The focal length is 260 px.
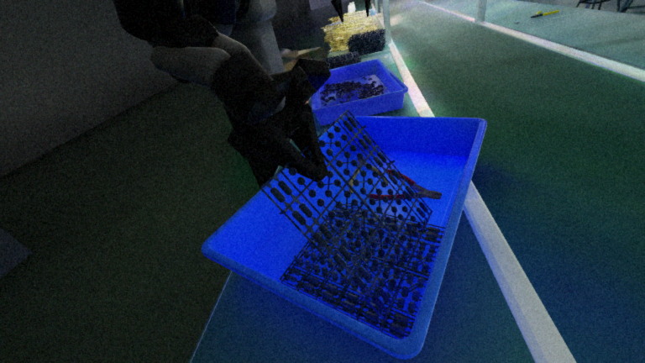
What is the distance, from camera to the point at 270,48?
0.855 metres

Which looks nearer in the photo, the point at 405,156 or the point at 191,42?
the point at 191,42

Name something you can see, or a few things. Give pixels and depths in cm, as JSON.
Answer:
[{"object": "dark plastic runner", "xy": [321, 242], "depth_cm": 26.2}]

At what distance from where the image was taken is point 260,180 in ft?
3.768

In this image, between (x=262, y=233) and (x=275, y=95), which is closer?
(x=275, y=95)

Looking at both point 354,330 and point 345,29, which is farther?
point 345,29

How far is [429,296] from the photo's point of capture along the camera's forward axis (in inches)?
9.82

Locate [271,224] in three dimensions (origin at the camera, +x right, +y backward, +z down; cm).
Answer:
(-9.3, -47.9, 7.9)

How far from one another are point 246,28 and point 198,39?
0.592m

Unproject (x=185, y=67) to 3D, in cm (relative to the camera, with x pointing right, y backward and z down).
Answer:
(-13.1, -25.1, -10.9)

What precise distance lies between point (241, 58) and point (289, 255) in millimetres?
301

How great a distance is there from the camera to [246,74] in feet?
0.814

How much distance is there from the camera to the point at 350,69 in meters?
1.148

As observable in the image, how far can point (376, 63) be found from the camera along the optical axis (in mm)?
1129

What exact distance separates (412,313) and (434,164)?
31.8cm

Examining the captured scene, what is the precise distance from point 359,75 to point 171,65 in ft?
3.341

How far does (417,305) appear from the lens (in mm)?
317

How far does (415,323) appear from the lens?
23.4 cm
